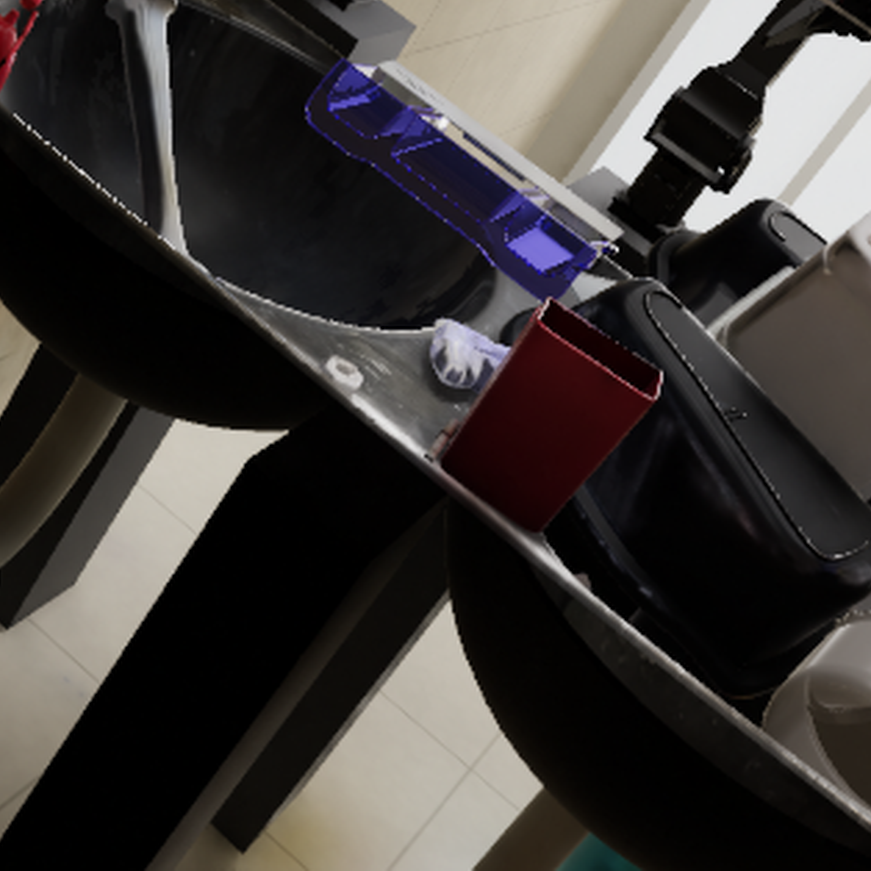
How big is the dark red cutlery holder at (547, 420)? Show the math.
Real span ≈ 12.6 cm
Edge pixels: (493, 507), (609, 335)
Span in the image = √((609 - 493)² + (507 - 335)²) = 207 px
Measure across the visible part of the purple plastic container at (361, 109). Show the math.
Real span ≈ 26.3 cm
Edge pixels: (326, 74), (585, 268)
Span in the image = √((585 - 326)² + (268 - 74)²) = 324 px
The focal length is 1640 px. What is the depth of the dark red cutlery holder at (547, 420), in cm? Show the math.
Distance from the camera = focal length · real span / span in the image = 1640 · 12.6 / 207 = 99.8 cm
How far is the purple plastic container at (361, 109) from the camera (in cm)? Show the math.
Distance from the camera = focal length · real span / span in the image = 1640 · 26.3 / 324 = 133.1 cm
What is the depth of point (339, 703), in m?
1.751
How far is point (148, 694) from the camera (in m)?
1.118
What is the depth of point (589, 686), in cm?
96.4
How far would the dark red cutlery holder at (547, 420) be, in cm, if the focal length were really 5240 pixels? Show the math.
Distance from the camera = focal length · real span / span in the image = 5240 · 12.6 / 207 = 319.0 cm
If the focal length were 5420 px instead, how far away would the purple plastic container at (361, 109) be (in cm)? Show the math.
Distance from the camera = focal length · real span / span in the image = 5420 · 26.3 / 324 = 440.0 cm
